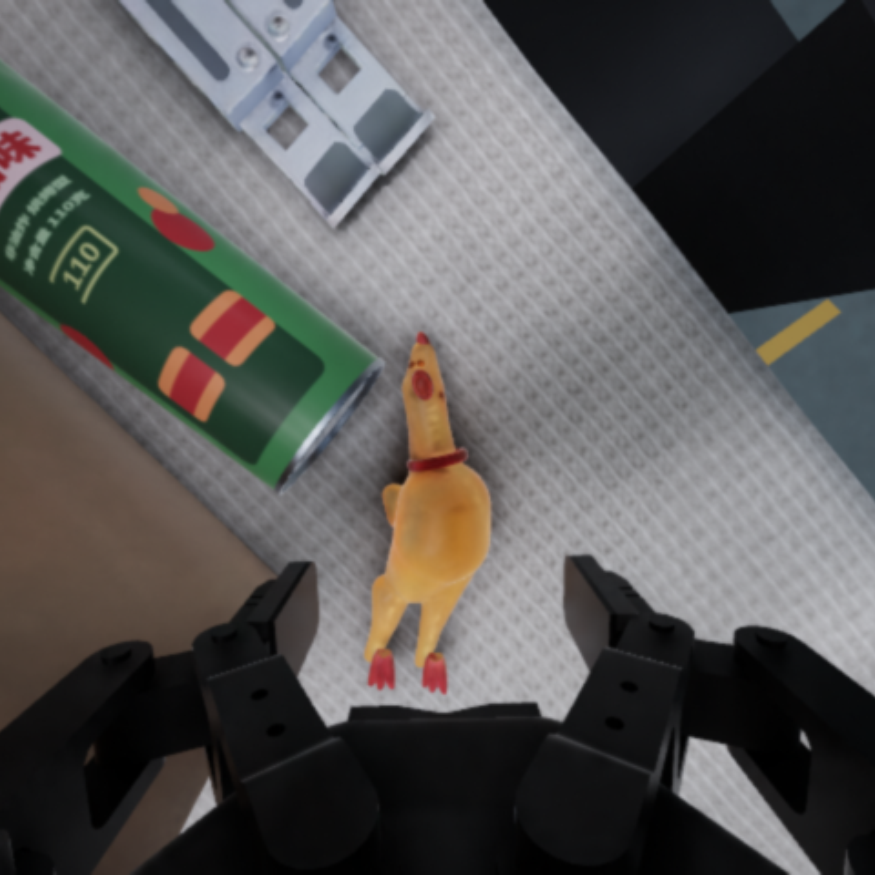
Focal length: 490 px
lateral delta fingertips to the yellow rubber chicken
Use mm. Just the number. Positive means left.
-7
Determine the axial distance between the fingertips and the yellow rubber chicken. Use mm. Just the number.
57
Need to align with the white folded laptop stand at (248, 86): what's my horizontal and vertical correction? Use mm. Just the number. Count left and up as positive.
[75, 174]
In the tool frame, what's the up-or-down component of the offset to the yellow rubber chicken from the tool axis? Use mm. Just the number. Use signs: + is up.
13
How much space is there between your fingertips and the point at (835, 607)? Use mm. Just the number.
222
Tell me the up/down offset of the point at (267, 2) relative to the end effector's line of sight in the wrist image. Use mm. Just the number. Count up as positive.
204
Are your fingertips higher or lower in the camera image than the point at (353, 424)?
Lower.
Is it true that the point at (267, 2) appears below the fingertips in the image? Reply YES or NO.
NO.
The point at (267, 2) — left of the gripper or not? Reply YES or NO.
YES.
